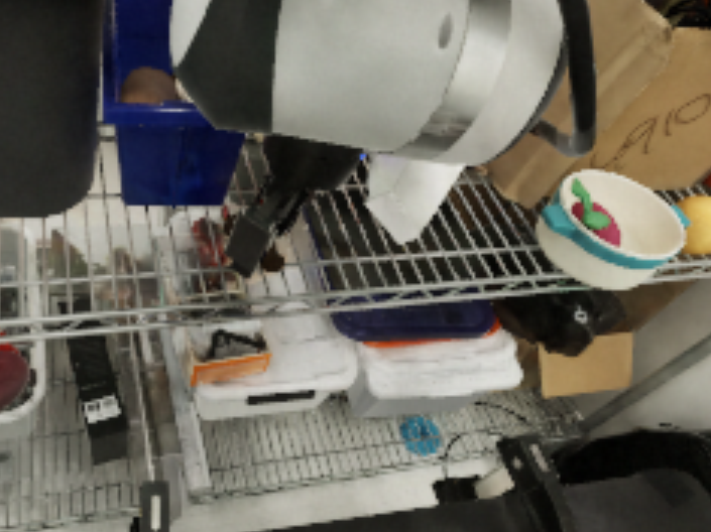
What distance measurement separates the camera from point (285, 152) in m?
0.425

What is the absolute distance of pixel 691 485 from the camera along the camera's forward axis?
51.5cm

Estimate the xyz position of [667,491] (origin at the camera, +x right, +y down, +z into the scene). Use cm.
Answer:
(22.3, 17.3, 50.3)

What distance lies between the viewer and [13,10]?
345 millimetres

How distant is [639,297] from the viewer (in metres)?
1.228

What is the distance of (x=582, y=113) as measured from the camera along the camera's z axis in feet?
0.966

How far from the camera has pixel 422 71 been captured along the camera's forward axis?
258 millimetres

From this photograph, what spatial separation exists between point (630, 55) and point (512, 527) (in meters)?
0.447

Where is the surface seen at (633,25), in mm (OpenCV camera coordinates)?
(242, -222, 630)

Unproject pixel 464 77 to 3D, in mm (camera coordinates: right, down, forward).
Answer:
(39, -78, 264)

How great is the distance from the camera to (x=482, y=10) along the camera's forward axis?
26.1 cm

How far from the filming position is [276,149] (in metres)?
0.429

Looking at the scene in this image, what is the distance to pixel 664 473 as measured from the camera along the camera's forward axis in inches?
20.21

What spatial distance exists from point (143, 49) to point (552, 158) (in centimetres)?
49.4
